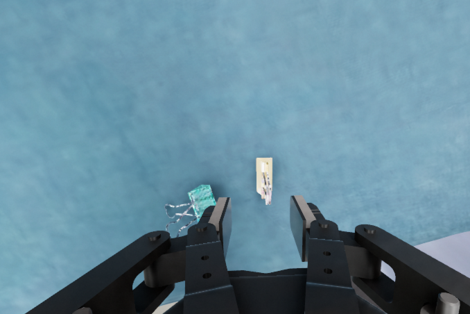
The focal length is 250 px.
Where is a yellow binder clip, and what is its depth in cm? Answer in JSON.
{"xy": [264, 178], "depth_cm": 20.4}
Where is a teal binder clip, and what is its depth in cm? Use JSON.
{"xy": [200, 200], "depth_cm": 22.3}
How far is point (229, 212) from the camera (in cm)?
14.8
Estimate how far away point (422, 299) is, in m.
0.08
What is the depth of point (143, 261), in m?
0.09
